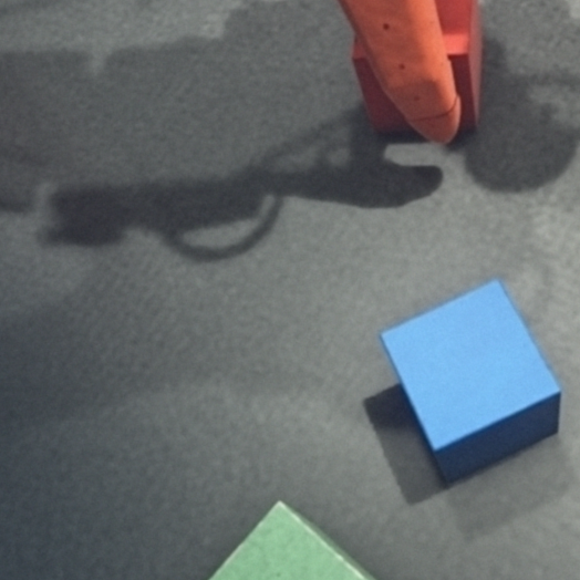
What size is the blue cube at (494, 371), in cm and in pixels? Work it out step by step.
True size ≈ 2.9 cm
Endpoints: (414, 409), (539, 350)
Size in the image = √((539 − 414)² + (409 − 350)²) = 138 px
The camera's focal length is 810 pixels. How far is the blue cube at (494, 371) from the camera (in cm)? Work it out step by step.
Distance from the camera = focal length × true size ÷ size in the image = 810 × 2.9 ÷ 138 = 17.0 cm
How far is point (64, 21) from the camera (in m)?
0.27
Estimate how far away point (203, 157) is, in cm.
23.7
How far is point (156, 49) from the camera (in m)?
0.26
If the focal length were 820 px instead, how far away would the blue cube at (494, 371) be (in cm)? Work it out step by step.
Distance from the camera = focal length × true size ÷ size in the image = 820 × 2.9 ÷ 138 = 17.2 cm
